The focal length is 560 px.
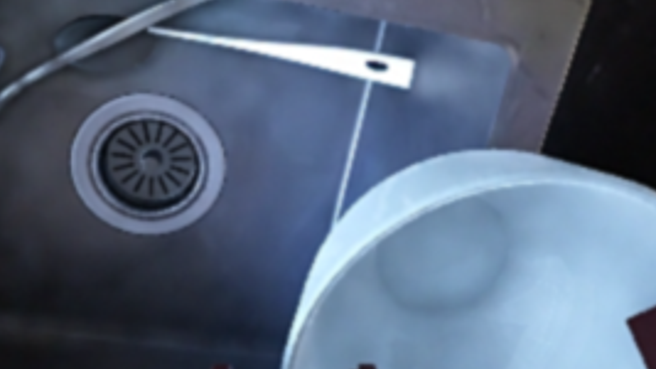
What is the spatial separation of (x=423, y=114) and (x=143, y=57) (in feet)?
0.648

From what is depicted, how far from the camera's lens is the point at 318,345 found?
0.168 m

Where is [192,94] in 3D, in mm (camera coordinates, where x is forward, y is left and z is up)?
(394, 98, 66)

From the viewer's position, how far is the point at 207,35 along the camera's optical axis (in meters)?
0.361

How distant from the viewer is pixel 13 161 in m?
0.394

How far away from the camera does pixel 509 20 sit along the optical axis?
21.3cm

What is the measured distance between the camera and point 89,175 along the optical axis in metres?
0.407

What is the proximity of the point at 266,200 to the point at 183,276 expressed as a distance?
9.2 cm

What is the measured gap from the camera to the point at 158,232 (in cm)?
43.2

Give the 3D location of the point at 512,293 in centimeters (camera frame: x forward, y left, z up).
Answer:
(19.9, -6.2, -3.6)

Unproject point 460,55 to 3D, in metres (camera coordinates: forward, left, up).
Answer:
(0.267, -0.063, 0.064)

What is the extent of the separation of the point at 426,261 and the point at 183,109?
0.837 feet

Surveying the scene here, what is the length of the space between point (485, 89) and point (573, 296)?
0.303 ft

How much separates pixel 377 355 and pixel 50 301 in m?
0.345

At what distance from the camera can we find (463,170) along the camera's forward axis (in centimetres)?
12.7

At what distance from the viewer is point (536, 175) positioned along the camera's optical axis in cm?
11.8

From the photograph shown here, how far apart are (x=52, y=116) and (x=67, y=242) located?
0.099m

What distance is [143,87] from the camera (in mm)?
386
